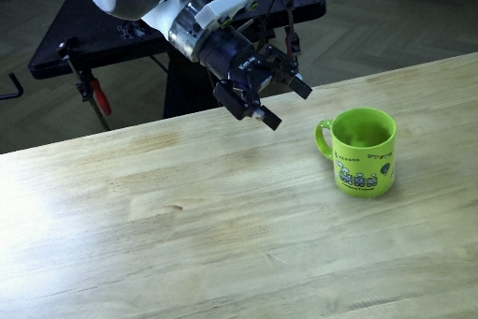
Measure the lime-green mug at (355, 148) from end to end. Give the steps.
Real size ≈ 12.4 cm
Edges: (355, 108), (355, 197)
Size in pixels = 197 - 108 = 89 px
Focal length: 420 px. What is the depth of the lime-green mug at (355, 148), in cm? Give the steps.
Depth = focal length * real size / size in pixels = 420 * 12.4 / 89 = 58.5 cm
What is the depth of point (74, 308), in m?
0.53
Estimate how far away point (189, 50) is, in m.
0.62
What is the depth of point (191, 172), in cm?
68.9
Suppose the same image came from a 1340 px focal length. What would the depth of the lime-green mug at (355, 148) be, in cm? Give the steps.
Depth = focal length * real size / size in pixels = 1340 * 12.4 / 89 = 186.7 cm
